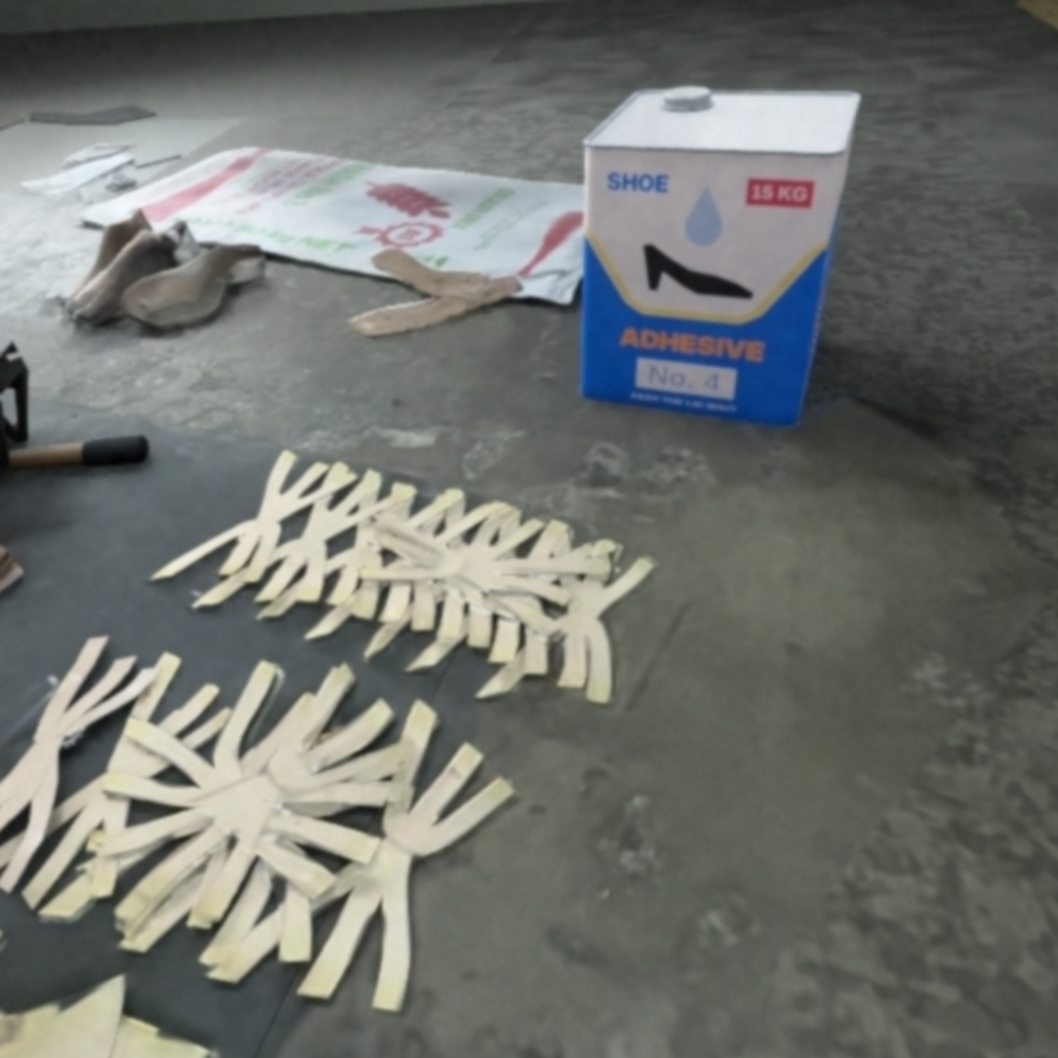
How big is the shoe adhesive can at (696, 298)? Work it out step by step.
True span: about 33.4 cm
Endpoints: (681, 412), (725, 92)
Span in the image = sqrt((725 - 681)^2 + (412 - 92)^2) = 323 px
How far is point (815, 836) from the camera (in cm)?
55.2
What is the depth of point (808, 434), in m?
0.913
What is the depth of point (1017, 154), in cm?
157.4
